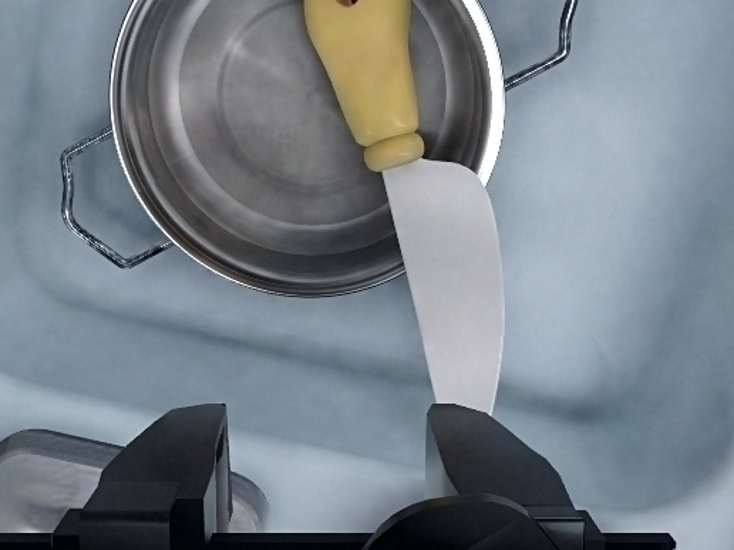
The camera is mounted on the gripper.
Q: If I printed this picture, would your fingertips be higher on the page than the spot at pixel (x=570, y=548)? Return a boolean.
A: True.
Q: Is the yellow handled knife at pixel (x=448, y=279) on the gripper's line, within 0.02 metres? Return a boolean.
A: False
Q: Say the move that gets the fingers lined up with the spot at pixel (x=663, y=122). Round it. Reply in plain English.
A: To point right at the spot at pixel (x=663, y=122), I need to shift 0.09 metres right and 0.06 metres up.
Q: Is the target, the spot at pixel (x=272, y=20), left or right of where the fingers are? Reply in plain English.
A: Horizontally, the spot at pixel (x=272, y=20) is offset from the gripper to the left.
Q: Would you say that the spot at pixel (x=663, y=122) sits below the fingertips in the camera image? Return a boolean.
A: False.
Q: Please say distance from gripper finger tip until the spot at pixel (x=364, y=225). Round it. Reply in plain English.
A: Measured at the fingertips, my distance to the spot at pixel (x=364, y=225) is 0.11 metres.
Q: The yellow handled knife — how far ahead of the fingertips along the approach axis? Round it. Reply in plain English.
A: Counting only the direction the gripper points, the yellow handled knife is ahead of the jaw tips by 0.07 metres.
